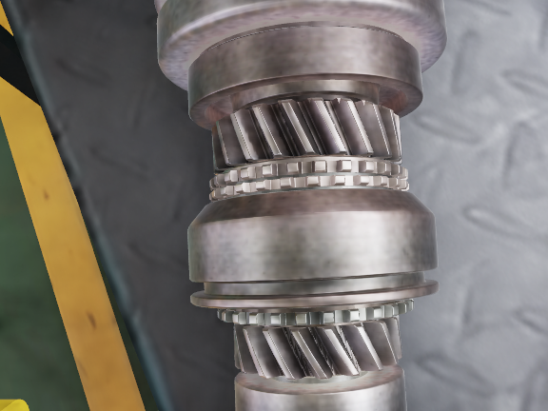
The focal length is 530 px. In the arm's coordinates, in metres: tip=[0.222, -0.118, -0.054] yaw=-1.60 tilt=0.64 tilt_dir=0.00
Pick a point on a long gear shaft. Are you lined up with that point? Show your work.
Long gear shaft: at (346, 239)
Going straight down, the gripper lands at: (303, 388)
Gap right in the image ~ 0.010 m
Gap up in the image ~ 0.035 m
Image right, in the arm's axes = (cos(yaw), sin(yaw)) = (cos(-1.60), sin(-1.60)) = (-0.029, -1.000)
Image up, in the arm's axes = (-sin(yaw), cos(yaw)) = (1.000, -0.029)
Move = gap right * image right + gap up * image up = 0.010 * (-0.029, -1.000) + 0.035 * (1.000, -0.029) = (0.035, -0.011) m
New position = tip + move = (0.222, -0.118) + (0.035, -0.011) = (0.257, -0.129) m
Distance to move = sqrt(0.035**2 + (-0.011)**2) = 0.037 m
Lined up (within 0.02 m)? 0.037 >= 0.02, so no
